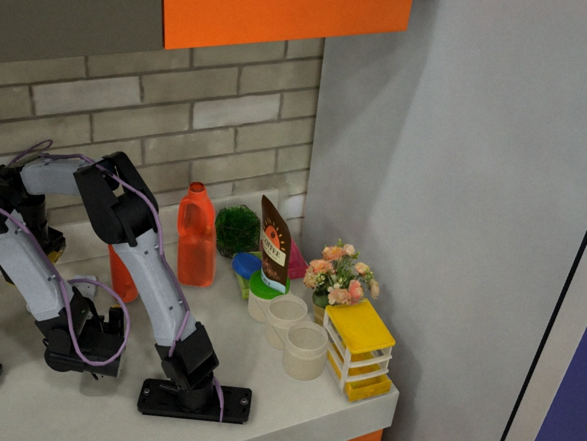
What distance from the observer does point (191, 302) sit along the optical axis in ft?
4.830

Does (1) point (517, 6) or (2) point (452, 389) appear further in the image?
(2) point (452, 389)

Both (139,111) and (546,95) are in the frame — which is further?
(139,111)

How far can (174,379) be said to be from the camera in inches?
46.12

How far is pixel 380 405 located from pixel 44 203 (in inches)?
29.07

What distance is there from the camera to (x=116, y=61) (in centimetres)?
134.9

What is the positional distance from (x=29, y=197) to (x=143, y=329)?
1.147 ft

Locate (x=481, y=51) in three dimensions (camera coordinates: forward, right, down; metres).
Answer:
(1.036, 0.284, -0.255)

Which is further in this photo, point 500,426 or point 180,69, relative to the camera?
point 180,69

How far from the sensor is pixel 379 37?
1.284 m

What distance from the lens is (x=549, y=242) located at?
0.978 meters

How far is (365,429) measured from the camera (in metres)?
1.344

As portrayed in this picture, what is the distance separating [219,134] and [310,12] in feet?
1.886

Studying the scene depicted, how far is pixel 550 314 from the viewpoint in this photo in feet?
3.291

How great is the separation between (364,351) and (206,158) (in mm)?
595

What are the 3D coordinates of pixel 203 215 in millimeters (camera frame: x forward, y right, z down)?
(1422, -187, -11)

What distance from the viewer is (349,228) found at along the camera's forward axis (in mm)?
1535
